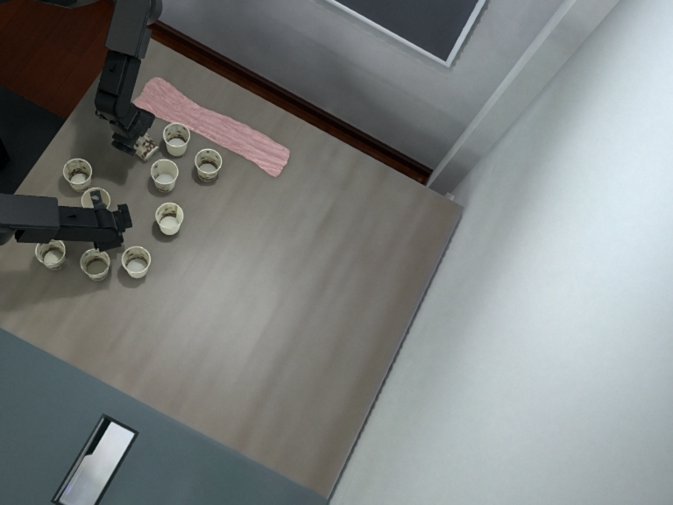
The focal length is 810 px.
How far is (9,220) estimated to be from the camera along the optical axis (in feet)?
6.046

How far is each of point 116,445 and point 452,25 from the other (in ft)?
5.209

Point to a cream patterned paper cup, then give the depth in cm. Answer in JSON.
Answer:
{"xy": [76, 180], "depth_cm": 236.8}

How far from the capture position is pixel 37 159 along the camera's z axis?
2.884 m

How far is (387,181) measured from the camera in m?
2.563

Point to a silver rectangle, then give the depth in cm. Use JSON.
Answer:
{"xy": [105, 451], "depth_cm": 216.5}

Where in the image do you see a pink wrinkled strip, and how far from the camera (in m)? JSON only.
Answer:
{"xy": [255, 141], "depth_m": 2.507}

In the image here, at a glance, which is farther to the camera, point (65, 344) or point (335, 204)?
point (335, 204)

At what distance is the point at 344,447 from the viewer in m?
2.289

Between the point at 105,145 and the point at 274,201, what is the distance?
52.9 cm

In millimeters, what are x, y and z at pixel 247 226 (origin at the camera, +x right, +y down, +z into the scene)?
(-267, -77, 2430)

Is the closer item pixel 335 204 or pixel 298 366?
pixel 298 366

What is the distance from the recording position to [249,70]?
3.334m

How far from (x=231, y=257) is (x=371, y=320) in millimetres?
454

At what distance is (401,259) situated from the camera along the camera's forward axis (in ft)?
8.180

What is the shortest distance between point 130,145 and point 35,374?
67.1 centimetres

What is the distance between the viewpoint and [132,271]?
2.319 metres

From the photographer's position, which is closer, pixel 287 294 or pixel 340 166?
pixel 287 294

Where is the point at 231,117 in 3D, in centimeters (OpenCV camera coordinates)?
(-32.6, -41.9, 252.7)

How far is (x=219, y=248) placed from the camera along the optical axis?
7.852 ft
